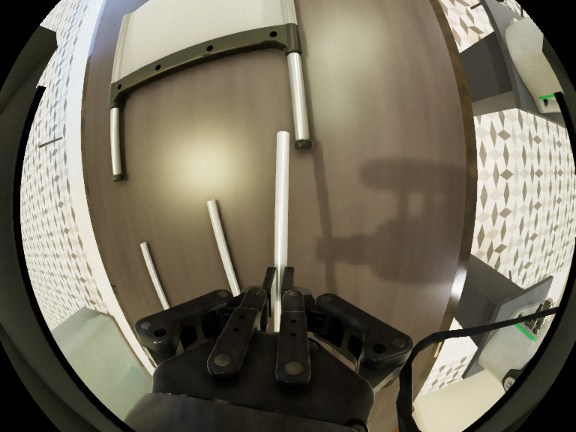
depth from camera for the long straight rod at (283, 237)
The camera is 0.158 metres from the long straight rod at (283, 237).

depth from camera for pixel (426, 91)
The camera is 0.183 metres from pixel (426, 91).

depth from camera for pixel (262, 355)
The camera is 0.073 metres from pixel (262, 355).

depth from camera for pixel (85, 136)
The camera is 0.230 metres from pixel (85, 136).

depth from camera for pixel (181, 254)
The camera is 0.254 metres from pixel (181, 254).

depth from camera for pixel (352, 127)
The camera is 0.203 metres from pixel (352, 127).

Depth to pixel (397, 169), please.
Maybe 0.208 metres.

